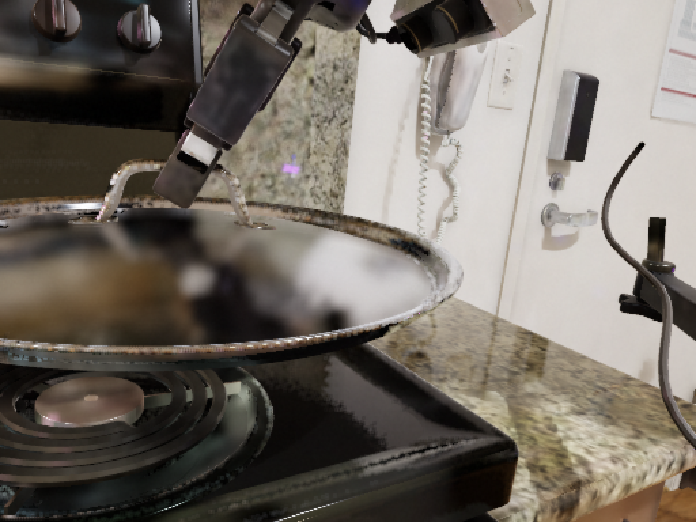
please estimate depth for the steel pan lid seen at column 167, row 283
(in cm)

The distance from the camera to the steel pan lid seen at column 167, row 283 is 24.5 centimetres.

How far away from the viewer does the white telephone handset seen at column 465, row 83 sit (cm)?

The white telephone handset seen at column 465, row 83 sits 93.0 centimetres from the camera.

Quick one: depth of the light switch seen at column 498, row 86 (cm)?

The distance between the lens and the light switch seen at column 498, row 86 is 106.8 centimetres.

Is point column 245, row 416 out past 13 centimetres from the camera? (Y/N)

Y

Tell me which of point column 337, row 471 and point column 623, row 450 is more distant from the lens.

Comparing point column 337, row 471 with point column 623, row 450, the object at greater depth is point column 623, row 450.

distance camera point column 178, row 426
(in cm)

Looking through the camera, point column 178, row 426 is about 27.3 centimetres away.

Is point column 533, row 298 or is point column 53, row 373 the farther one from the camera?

Of point column 533, row 298 and point column 53, row 373, the one sitting further away is point column 533, row 298.

